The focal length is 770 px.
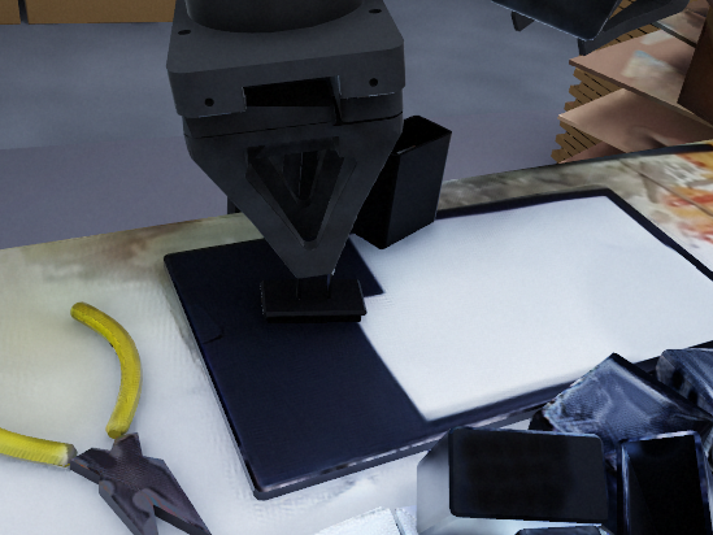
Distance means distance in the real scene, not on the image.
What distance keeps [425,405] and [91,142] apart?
1700mm

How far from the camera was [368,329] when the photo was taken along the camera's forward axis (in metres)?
0.320

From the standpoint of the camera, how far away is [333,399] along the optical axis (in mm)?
286

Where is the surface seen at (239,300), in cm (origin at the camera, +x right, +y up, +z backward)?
(-4.9, -1.4, -32.5)

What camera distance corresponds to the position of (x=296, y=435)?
0.889 ft

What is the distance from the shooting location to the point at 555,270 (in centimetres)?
36.8

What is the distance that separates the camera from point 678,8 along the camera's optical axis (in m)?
0.419

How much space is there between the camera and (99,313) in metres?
0.306

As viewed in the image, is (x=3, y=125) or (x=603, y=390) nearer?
(x=603, y=390)

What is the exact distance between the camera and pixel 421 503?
23.8cm

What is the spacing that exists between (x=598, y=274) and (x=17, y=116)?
71.55 inches

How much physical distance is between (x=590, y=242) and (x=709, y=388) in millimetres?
129

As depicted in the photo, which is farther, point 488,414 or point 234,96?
point 488,414

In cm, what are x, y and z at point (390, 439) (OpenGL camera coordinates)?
(1.2, -6.0, -27.4)

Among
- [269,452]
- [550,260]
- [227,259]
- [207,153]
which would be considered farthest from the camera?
[550,260]

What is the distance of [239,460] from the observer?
26.6cm

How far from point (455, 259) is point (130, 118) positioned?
5.662 feet
